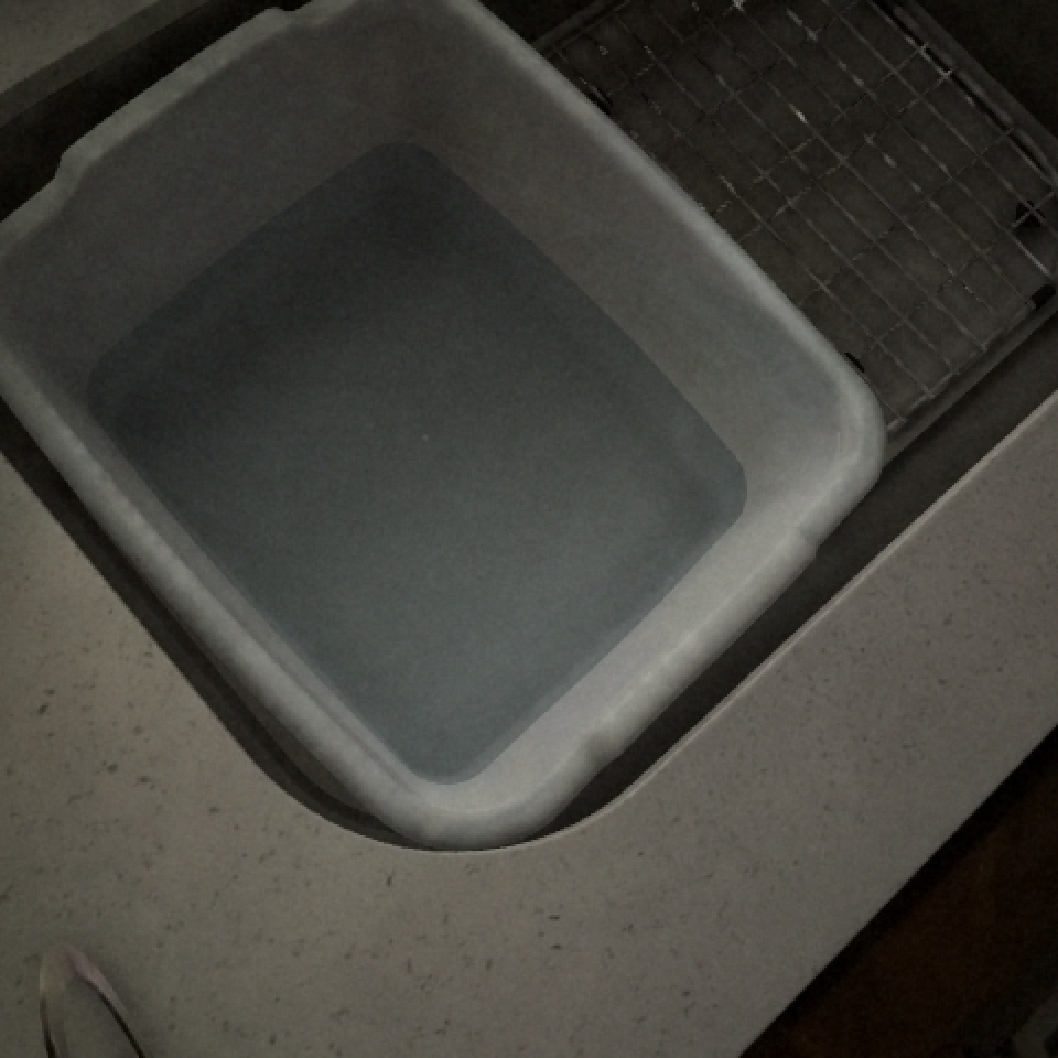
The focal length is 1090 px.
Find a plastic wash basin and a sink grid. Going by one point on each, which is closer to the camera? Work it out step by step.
Plastic wash basin: pixel (309, 338), depth ~ 62.4 cm
Sink grid: pixel (1026, 212), depth ~ 77.8 cm
Depths: 62.4 < 77.8
Closer to the camera: plastic wash basin
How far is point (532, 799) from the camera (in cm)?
46.3
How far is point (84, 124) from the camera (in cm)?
53.6
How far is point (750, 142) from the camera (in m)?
0.799
